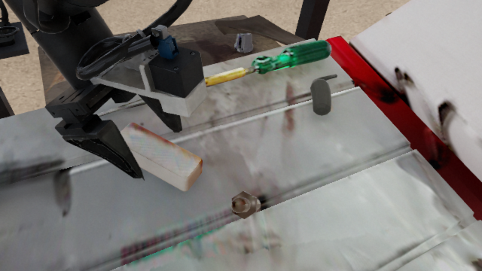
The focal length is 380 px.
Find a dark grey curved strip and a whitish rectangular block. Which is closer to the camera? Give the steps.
Dark grey curved strip: at (261, 25), depth ≈ 67.9 cm
Whitish rectangular block: at (149, 154), depth ≈ 39.7 cm
Compare the depths: 39.7 < 67.9
Closer to the camera: whitish rectangular block
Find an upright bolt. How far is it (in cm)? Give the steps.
Pixel: (245, 201)
Edge pixels: (231, 198), (256, 211)
Apparent size = √((256 − 231)² + (211 − 198)²) = 28 px
True size ≈ 2.5 cm
Distance from the camera = focal length × true size / apparent size = 380 × 2.5 / 28 = 33.9 cm
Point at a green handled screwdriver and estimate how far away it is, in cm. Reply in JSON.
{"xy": [298, 53], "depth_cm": 52.8}
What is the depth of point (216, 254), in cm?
36.7
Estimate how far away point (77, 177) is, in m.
0.404
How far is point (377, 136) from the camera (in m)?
0.485
